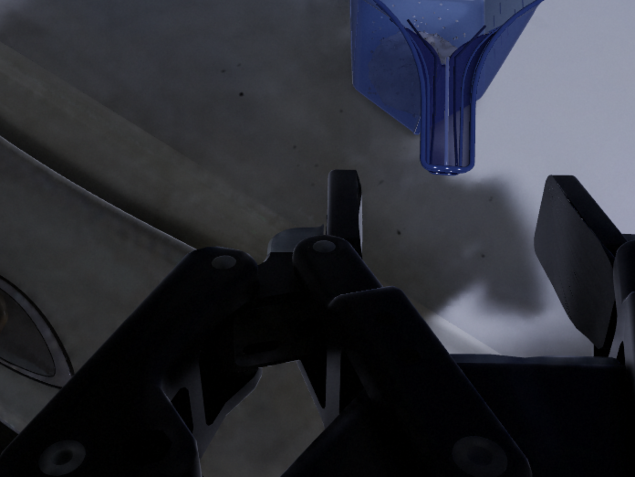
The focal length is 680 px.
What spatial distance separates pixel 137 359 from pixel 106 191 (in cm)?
20.7

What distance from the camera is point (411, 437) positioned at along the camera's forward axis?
7.9cm

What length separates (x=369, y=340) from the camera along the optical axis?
94 millimetres

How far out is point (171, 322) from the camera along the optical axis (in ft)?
0.341

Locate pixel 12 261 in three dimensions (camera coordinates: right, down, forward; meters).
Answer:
(-0.131, 0.010, 0.290)

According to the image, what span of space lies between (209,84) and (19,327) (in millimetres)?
132

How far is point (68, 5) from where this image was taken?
0.929 ft

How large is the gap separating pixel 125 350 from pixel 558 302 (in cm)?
18.7

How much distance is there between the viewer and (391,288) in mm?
105

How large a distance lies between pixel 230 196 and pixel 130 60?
0.070 meters

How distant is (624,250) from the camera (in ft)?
0.412

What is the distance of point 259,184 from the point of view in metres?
0.263

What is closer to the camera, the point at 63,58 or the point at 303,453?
the point at 303,453

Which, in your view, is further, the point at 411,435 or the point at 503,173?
the point at 503,173

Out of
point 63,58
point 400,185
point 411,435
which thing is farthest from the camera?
point 63,58

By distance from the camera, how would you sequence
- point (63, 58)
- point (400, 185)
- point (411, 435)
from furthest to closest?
point (63, 58) > point (400, 185) > point (411, 435)

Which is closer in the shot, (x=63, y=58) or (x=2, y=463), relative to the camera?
(x=2, y=463)

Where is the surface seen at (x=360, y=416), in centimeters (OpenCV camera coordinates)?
(0.6, 2.4, 9.1)

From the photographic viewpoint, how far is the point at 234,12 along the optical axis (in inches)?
11.14

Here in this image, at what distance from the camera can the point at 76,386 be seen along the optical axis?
0.091 metres

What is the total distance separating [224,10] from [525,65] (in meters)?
0.127

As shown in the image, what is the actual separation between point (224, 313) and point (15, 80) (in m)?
0.225

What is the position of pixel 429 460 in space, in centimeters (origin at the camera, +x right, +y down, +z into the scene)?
(1.3, 2.5, 7.6)
